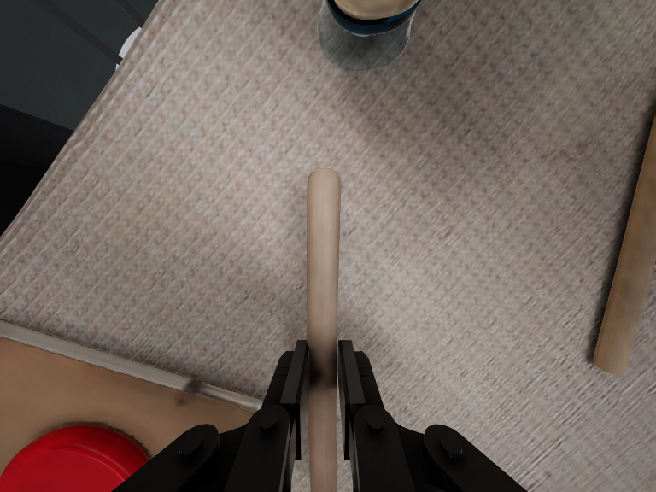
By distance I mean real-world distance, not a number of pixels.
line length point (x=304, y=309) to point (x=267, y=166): 11 cm
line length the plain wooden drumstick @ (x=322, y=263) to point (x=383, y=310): 9 cm
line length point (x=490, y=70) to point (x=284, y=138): 14 cm
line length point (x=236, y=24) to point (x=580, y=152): 25 cm
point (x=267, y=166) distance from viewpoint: 14 cm
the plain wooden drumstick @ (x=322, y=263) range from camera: 8 cm
